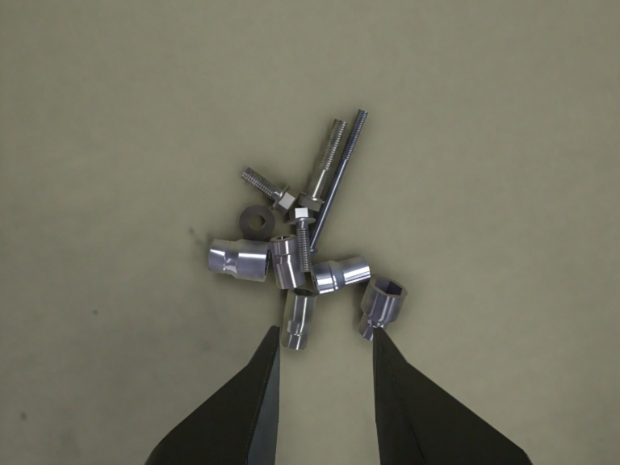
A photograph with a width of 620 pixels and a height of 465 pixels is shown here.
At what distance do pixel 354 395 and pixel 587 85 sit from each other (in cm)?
17.2

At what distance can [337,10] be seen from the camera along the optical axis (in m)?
0.251

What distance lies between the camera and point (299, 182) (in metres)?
0.266

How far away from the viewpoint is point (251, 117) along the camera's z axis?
258mm

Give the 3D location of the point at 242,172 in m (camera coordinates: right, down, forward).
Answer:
(-0.029, -0.026, 0.263)

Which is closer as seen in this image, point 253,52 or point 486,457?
point 486,457

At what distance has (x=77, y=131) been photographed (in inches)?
10.03

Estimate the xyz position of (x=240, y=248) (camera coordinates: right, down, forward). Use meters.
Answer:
(-0.029, 0.006, 0.255)

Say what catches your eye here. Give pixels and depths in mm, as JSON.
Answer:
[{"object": "large silver socket", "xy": [378, 294], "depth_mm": 260}, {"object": "dark grey ring", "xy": [249, 232], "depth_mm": 262}, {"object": "long thin metal rod", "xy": [355, 134], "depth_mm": 258}, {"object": "short silver flange bolt", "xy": [287, 194], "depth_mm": 254}]

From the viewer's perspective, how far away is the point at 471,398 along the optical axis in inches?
11.57

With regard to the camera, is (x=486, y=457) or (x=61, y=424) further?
(x=61, y=424)

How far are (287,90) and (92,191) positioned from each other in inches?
3.64

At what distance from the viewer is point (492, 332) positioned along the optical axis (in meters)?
0.287

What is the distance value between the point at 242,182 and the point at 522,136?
123 mm

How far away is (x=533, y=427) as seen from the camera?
30.0 centimetres

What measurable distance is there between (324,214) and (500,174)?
0.080 metres

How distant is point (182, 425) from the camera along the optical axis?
13.3 centimetres

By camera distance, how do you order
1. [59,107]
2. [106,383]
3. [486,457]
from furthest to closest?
[106,383] → [59,107] → [486,457]
